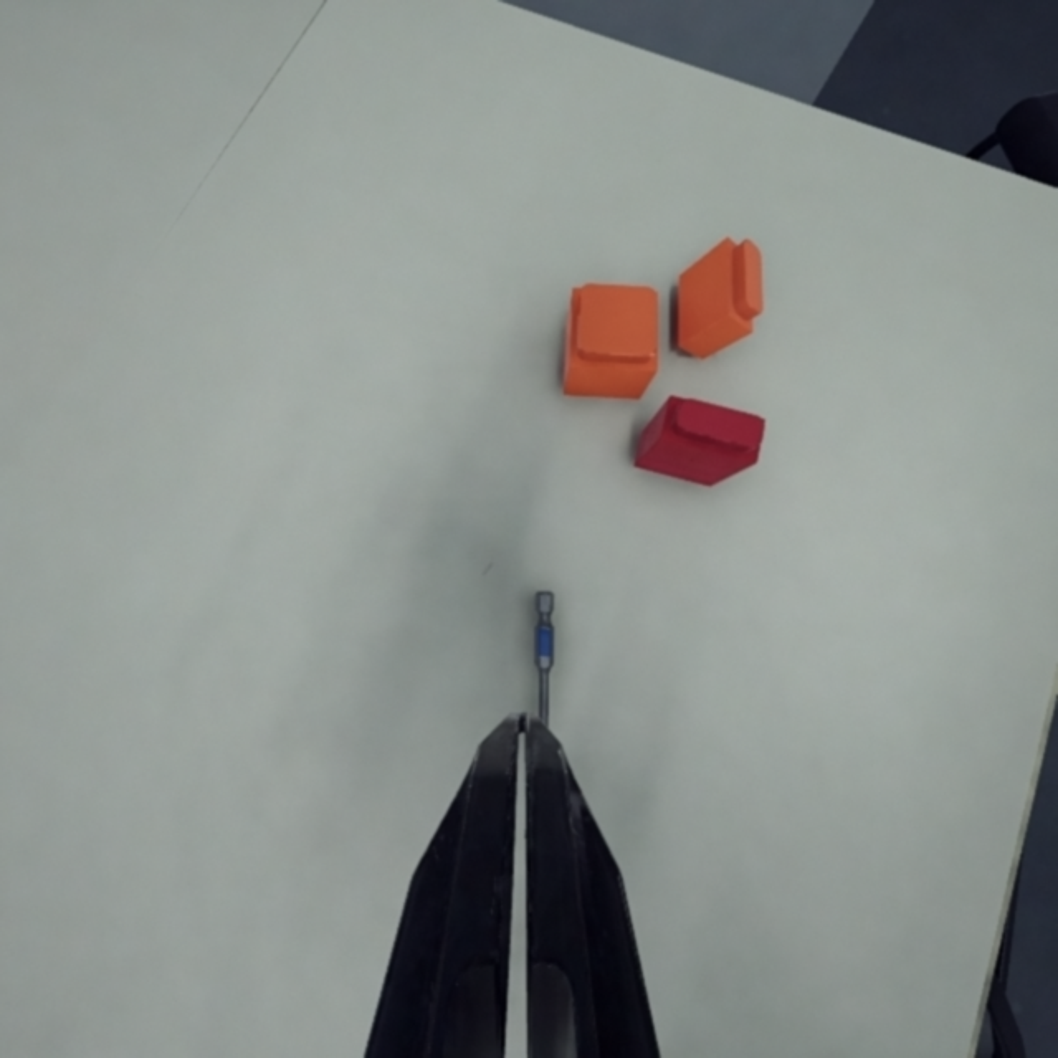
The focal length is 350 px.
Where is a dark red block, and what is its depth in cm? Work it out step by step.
Position in the image: (690, 437)
Edges: (643, 428), (758, 457)
Apparent span = √((758 − 643)² + (457 − 428)²) = 119 px
Real span ≈ 4.0 cm
Depth = focal length × real span / apparent span = 350 × 4.0 / 119 = 11.8 cm
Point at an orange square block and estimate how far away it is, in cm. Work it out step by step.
Position in the image: (595, 324)
Edges: (565, 338), (657, 343)
Apparent span = √((657 − 565)² + (343 − 338)²) = 92 px
Real span ≈ 3.2 cm
Depth = focal length × real span / apparent span = 350 × 3.2 / 92 = 12.2 cm
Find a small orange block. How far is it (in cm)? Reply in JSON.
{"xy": [726, 271], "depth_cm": 12.3}
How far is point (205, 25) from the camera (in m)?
0.169
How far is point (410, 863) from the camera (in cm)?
12.0
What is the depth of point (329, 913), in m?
0.118
